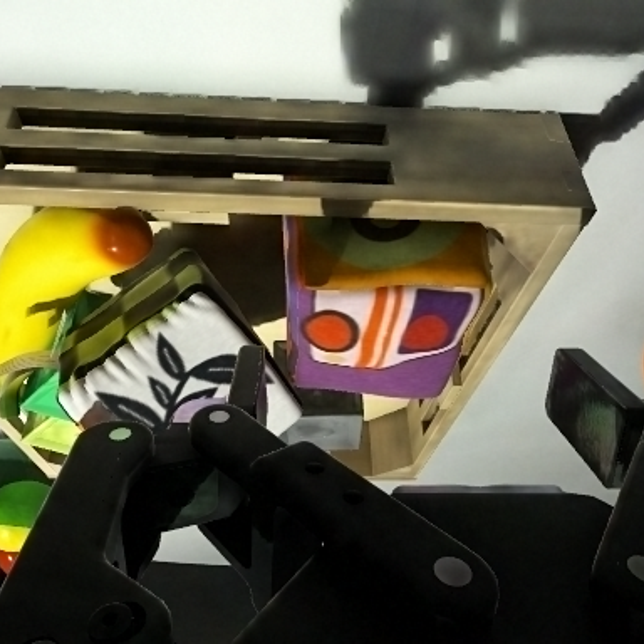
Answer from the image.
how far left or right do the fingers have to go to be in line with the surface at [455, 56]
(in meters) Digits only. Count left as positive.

-0.028

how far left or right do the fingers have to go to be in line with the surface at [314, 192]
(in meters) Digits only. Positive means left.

+0.025

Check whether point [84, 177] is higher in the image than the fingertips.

yes

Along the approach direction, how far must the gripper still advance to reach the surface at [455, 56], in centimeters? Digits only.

7.2

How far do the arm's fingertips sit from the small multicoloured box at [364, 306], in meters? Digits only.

0.029

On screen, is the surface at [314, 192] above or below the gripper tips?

above

